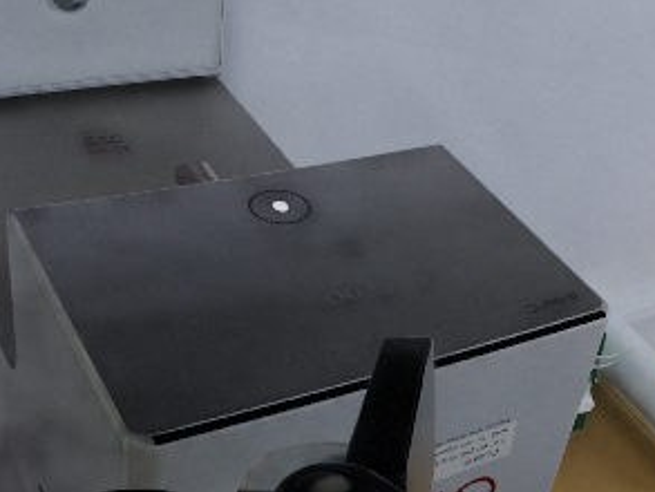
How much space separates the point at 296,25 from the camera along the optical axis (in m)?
0.720

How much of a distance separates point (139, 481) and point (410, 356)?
19.3 centimetres

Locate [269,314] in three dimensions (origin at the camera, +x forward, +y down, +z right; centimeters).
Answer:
(36.2, 2.3, -1.8)

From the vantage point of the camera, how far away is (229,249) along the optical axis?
39.0cm

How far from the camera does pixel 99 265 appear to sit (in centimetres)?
37.5

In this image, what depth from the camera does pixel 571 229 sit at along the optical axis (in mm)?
971

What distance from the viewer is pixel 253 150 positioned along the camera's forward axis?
2.058ft

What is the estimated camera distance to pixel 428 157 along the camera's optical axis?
0.458m

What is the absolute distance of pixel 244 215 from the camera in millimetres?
408

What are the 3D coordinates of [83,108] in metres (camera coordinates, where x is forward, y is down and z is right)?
(0.645, -0.078, -0.136)

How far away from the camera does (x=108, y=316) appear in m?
0.354

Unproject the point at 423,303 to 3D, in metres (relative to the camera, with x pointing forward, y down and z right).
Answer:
(0.375, 0.020, 0.034)

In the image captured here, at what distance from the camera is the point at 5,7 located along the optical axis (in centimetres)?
60.8
